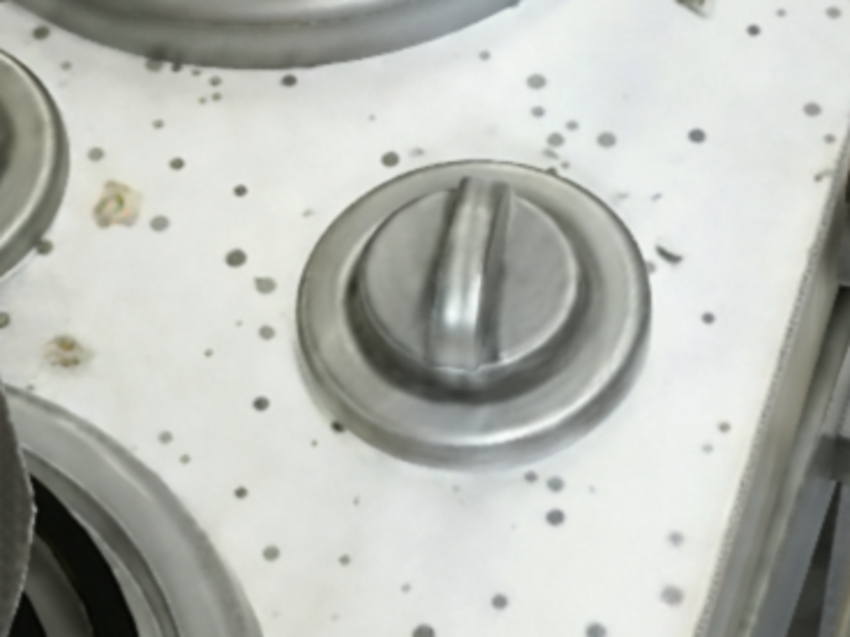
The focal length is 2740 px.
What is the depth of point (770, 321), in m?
0.41
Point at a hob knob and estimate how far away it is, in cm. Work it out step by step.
Pixel: (423, 298)
Edge pixels: (368, 339), (570, 238)
Size in pixels = √((570 − 368)² + (339 − 238)²) = 226 px
Real size ≈ 3.4 cm
Depth = focal length × real size / size in pixels = 2740 × 3.4 / 226 = 41.2 cm
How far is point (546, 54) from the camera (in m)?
0.44
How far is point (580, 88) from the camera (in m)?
0.44
